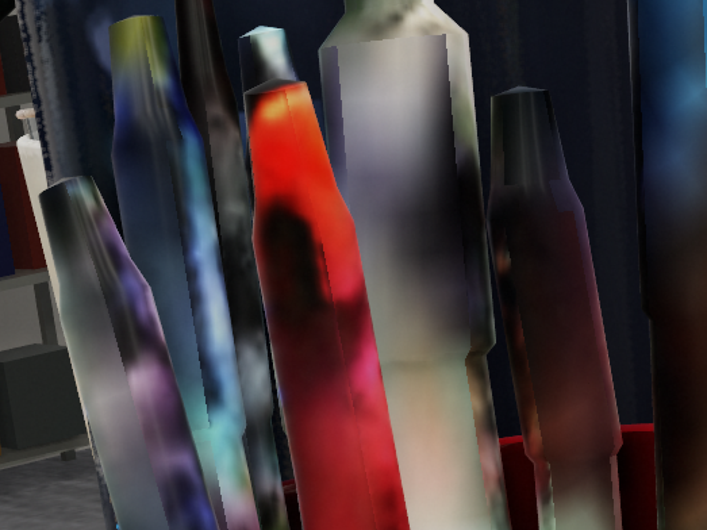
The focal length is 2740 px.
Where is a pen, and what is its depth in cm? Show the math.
Location: (591, 514)
Edges: (505, 341), (602, 325)
Size in the image = √((602 - 505)² + (341 - 325)²) = 98 px
Real size ≈ 1.1 cm
Depth = focal length × real size / size in the image = 2740 × 1.1 / 98 = 30.8 cm
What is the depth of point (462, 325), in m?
0.329
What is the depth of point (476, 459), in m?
0.332
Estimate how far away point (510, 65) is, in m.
0.359
